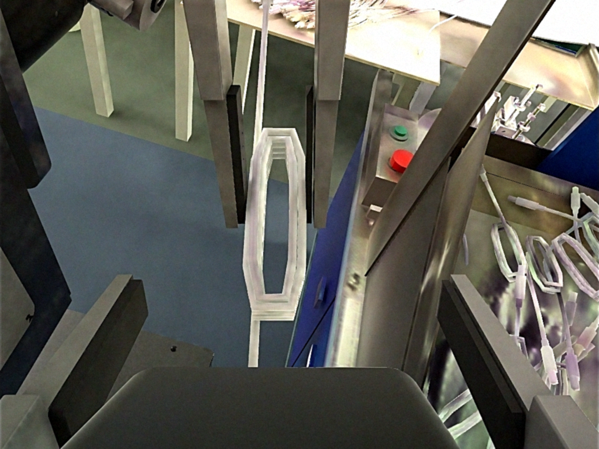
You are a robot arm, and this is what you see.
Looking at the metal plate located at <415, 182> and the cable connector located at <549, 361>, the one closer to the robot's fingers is the cable connector.
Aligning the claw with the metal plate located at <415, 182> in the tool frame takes 5.2 inches to the right and 4.0 inches down.
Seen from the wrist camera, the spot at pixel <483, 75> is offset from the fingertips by 6.4 inches to the right.
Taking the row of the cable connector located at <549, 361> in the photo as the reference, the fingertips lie above it.
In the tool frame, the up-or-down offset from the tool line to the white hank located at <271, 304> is 0.3 inches down.
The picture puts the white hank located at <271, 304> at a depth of 5.2 inches.
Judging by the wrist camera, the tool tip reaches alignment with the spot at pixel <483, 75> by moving up.
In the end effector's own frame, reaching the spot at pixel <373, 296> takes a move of 3.7 inches to the right, 9.7 inches down and 13.7 inches forward.
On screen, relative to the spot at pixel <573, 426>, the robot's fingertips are higher.
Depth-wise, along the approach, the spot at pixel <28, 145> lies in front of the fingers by 6.6 inches.
